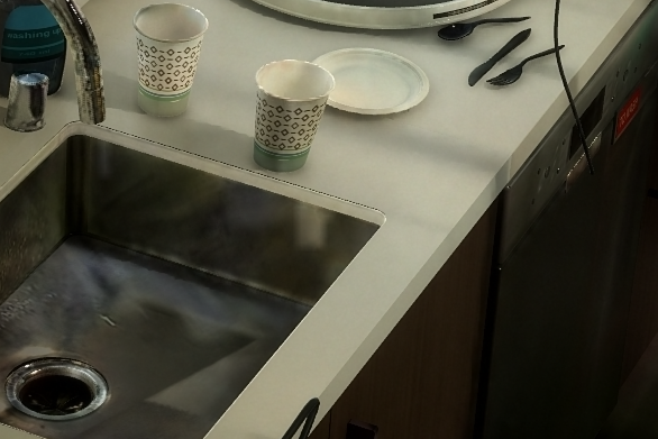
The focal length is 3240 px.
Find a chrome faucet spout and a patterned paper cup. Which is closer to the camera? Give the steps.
Chrome faucet spout: at (56, 3), depth ≈ 336.8 cm
Patterned paper cup: at (162, 79), depth ≈ 380.2 cm
Comparison: 336.8 < 380.2
Closer to the camera: chrome faucet spout
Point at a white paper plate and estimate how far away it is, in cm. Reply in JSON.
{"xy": [369, 82], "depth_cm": 393.5}
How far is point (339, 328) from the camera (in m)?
3.504
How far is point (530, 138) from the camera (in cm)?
388.2
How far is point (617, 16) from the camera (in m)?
4.117
